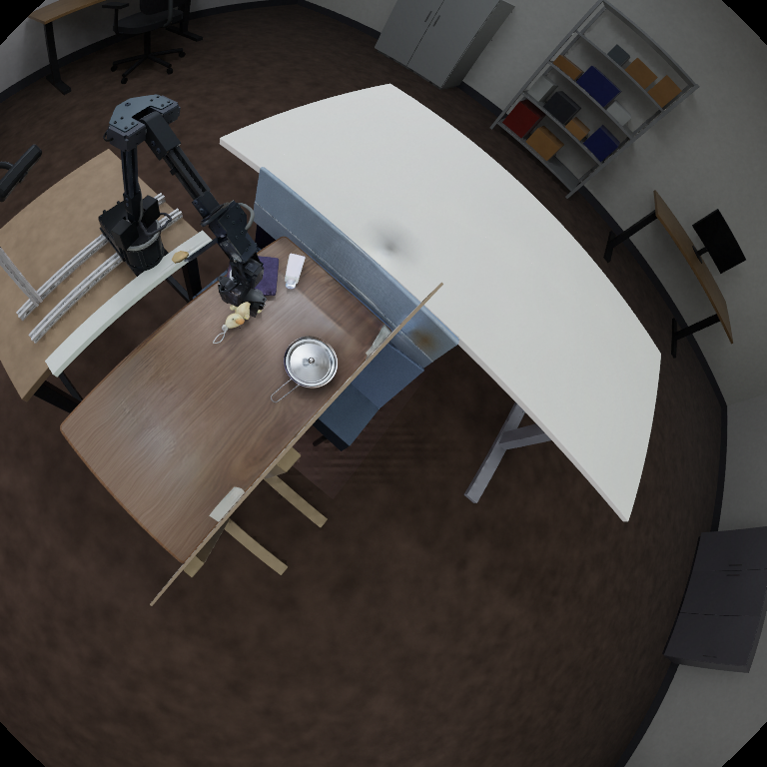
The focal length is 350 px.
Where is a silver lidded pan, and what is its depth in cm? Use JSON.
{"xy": [318, 358], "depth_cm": 68.7}
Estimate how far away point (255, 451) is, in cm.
61.4
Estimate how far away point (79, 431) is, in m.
0.487
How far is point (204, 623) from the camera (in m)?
0.971
